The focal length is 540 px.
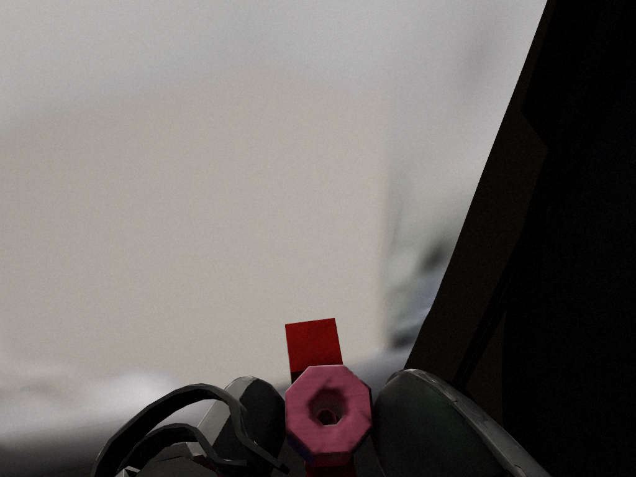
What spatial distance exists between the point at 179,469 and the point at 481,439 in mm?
79

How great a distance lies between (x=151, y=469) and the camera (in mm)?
64

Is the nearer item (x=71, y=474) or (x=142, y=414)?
(x=142, y=414)

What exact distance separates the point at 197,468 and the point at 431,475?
7.1 centimetres

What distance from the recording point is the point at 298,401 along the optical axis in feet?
0.440

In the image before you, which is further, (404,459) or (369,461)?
(369,461)

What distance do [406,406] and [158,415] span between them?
0.219 ft

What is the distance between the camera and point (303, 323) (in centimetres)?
16.9

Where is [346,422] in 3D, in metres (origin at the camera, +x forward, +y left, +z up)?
(0.132, -0.007, -0.045)

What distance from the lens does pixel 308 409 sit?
0.133 metres

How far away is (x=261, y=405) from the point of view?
13.5cm

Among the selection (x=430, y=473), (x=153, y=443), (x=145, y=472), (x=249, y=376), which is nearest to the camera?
(x=145, y=472)

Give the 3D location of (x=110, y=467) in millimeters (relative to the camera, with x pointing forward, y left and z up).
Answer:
(76, 29, -32)

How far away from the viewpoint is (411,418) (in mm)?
125

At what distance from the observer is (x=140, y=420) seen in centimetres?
7.8

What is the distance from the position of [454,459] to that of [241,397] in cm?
5.3

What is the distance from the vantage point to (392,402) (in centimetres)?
13.1
